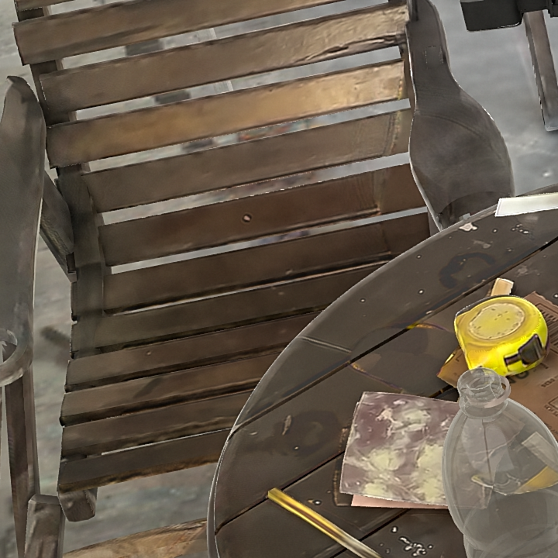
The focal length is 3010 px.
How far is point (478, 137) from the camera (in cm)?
309.2
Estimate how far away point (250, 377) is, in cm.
316.8
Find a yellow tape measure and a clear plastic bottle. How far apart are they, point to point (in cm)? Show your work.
Yellow tape measure: pixel (525, 343), depth: about 256.8 cm
Clear plastic bottle: pixel (509, 457), depth: about 209.9 cm
Gap across the image: about 7.6 cm
Depth gap = 256.8 - 209.9 = 46.9 cm
Total distance = sqrt(gap across the image^2 + depth gap^2) = sqrt(7.6^2 + 46.9^2) = 47.5 cm
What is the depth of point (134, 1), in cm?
332.5
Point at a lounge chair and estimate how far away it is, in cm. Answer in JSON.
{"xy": [188, 393], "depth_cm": 317.1}
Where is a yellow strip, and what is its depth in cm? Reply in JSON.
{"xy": [297, 505], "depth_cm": 252.6}
